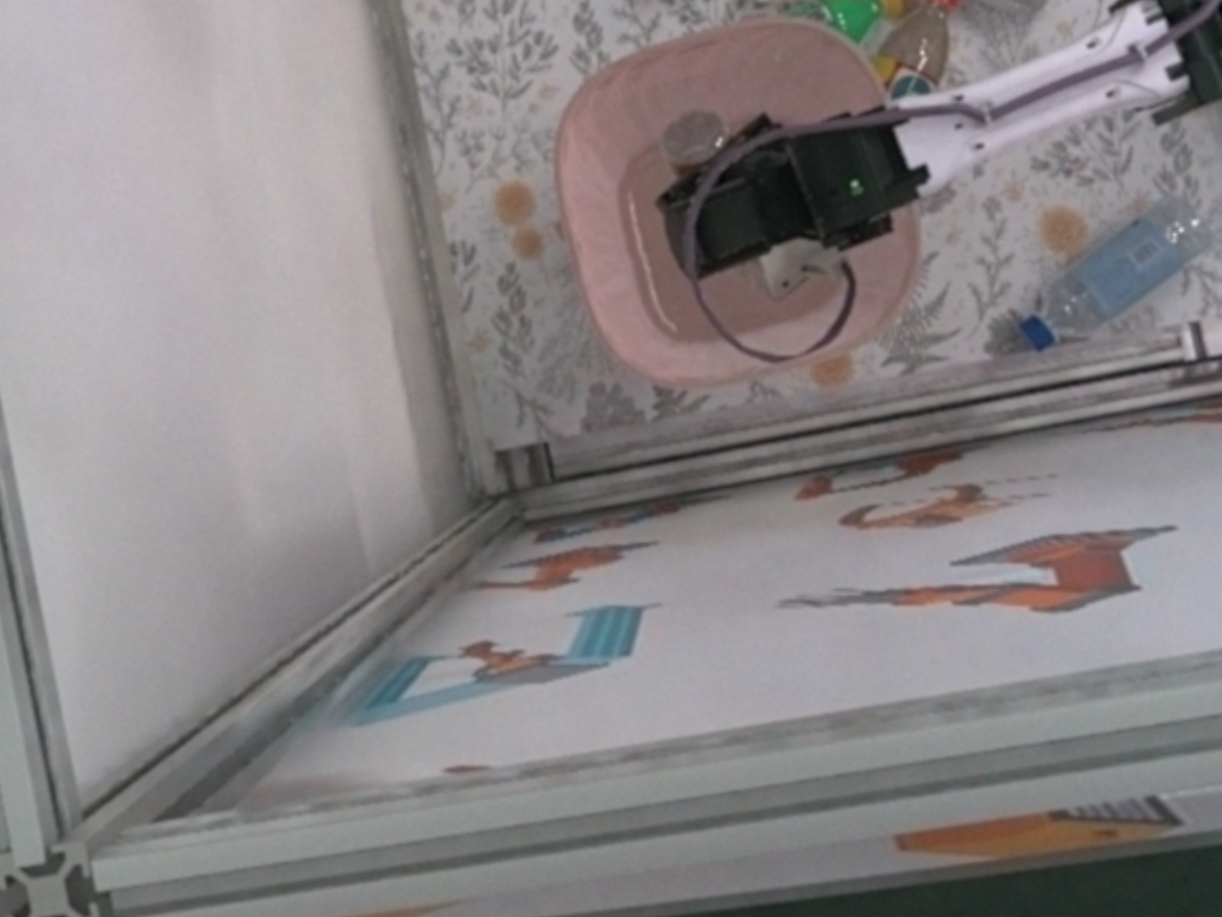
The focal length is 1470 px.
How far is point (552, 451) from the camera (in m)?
1.397
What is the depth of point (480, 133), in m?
1.384
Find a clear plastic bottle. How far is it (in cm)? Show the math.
Location: (1145, 268)
Opposite edges: (1044, 328), (1197, 214)
Apparent size = √((1197 − 1044)² + (328 − 214)²) = 191 px
Real size ≈ 15.5 cm
Distance from the camera = focal length × real size / apparent size = 1470 × 15.5 / 191 = 119.3 cm
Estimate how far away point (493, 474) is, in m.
1.407
